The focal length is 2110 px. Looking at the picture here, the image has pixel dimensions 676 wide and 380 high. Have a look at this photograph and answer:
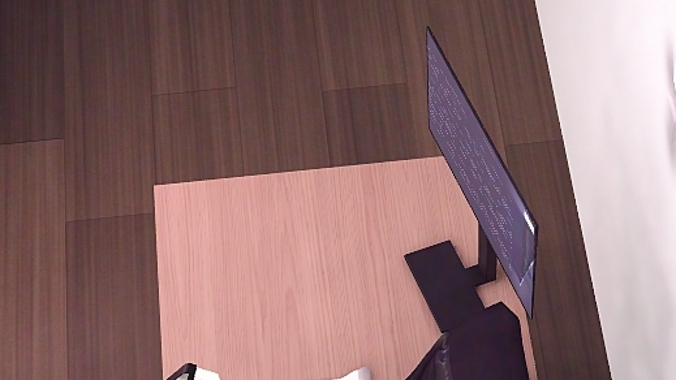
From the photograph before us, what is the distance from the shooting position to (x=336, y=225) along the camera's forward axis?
15.420 ft

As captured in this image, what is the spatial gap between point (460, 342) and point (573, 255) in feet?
5.205

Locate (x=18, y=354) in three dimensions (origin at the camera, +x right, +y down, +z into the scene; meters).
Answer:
(-0.821, 0.424, 5.419)

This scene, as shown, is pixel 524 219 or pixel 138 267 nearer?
pixel 524 219

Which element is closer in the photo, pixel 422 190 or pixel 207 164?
pixel 422 190

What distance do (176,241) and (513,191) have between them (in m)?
0.931

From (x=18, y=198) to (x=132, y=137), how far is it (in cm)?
36.1

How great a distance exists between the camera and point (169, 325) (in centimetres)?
455.6

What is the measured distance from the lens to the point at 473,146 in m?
4.279

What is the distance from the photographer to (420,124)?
582.6cm

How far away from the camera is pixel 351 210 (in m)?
4.725

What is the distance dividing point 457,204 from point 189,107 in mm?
1393

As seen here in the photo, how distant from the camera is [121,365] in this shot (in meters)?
5.385

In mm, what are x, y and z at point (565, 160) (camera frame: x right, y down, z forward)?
(617, -79, 5723)

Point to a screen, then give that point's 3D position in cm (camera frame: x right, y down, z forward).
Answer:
[438,273], at (21.8, 18.3, 459.1)

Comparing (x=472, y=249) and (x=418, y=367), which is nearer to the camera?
(x=418, y=367)

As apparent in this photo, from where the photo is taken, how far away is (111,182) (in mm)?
5751

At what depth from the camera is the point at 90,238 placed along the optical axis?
563.7 cm
